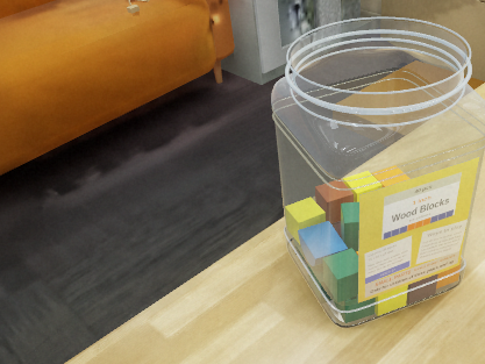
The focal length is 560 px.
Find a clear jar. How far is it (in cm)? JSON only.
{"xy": [415, 112], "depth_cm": 32.7}
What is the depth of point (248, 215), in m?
1.733
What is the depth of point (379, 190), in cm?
34.8
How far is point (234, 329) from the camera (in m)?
0.440
